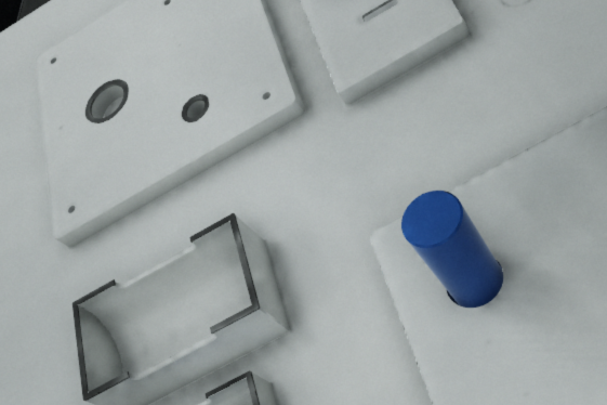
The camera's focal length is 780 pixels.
1. Do you know how wide the blue cylinder seen at x=426, y=225 is?
I'd estimate 1.5cm.
